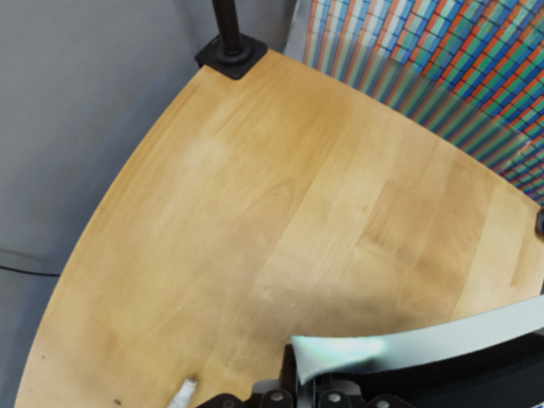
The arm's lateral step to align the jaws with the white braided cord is 138 millimetres to the left.
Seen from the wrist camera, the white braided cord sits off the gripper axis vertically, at 154 millimetres down.
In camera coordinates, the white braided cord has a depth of 224 millimetres.
